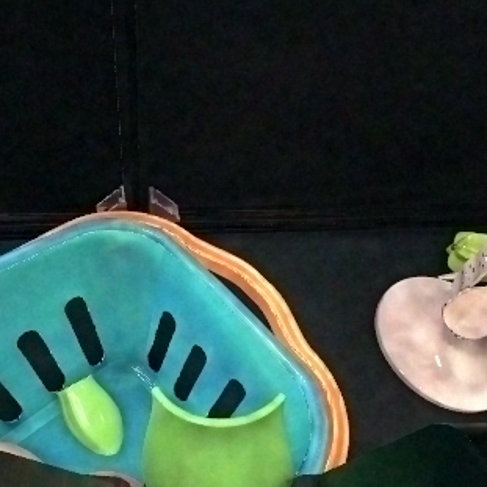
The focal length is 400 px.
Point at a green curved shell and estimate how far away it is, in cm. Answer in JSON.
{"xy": [232, 461], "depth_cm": 7.6}
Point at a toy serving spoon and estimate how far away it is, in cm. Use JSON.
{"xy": [458, 313], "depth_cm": 31.5}
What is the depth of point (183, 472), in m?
0.079
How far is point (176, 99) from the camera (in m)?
0.297
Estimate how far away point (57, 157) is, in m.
0.321
